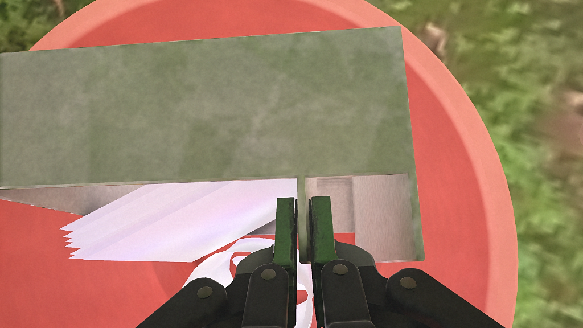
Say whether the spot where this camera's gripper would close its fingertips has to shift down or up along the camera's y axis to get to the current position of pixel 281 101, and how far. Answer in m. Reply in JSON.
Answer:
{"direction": "up", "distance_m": 0.047}

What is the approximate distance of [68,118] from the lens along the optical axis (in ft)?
0.500

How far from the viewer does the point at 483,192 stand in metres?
0.176

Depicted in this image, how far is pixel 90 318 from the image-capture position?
0.263 meters

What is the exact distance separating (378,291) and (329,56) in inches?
3.44

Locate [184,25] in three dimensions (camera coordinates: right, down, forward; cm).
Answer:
(-6.3, -8.1, 22.7)

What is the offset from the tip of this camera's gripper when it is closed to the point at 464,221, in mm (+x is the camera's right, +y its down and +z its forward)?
(83, 6, 37)

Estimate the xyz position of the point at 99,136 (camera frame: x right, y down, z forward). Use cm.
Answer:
(-7.4, -1.0, 14.9)

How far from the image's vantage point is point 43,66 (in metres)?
0.159

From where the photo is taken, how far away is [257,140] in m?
0.143

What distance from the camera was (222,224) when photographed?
0.305 metres

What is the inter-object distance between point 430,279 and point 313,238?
4.0cm

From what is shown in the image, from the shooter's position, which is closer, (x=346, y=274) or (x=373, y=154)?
(x=346, y=274)

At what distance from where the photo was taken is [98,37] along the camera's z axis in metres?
0.210

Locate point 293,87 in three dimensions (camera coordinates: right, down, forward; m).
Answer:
(0.001, -0.029, 0.147)

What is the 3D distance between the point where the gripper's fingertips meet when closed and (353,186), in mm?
223

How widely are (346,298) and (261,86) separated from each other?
0.083 metres

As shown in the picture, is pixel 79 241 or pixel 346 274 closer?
pixel 346 274

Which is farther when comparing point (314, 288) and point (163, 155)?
point (163, 155)

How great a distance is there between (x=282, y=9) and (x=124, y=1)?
0.081m

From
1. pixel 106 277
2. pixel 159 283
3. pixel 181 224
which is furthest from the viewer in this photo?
pixel 159 283

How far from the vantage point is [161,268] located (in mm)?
365

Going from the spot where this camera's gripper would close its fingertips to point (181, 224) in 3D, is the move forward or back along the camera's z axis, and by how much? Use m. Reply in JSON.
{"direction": "forward", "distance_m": 0.090}

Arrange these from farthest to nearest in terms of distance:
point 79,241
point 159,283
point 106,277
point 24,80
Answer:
point 159,283 → point 106,277 → point 79,241 → point 24,80

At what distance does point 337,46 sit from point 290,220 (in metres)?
0.069

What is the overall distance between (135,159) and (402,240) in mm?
107

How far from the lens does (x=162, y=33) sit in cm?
22.9
